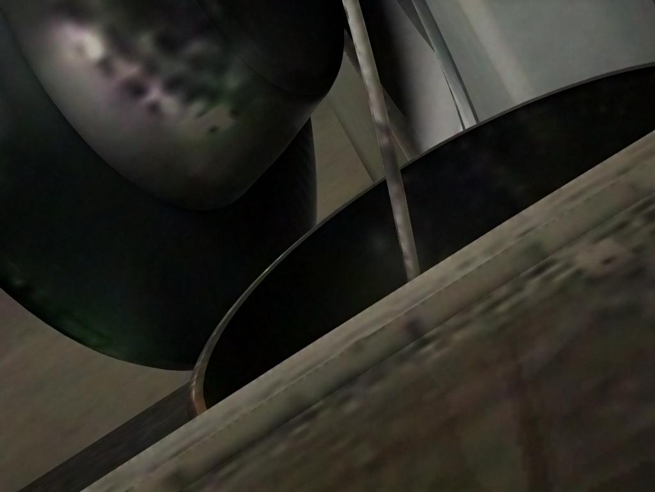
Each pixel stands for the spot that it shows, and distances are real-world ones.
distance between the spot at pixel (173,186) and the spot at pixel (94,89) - 10 cm
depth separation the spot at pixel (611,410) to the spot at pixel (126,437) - 162 cm
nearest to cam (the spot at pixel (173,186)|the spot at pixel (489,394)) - the spot at pixel (489,394)
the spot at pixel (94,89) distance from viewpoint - 90 cm
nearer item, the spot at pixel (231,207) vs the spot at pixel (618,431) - the spot at pixel (618,431)
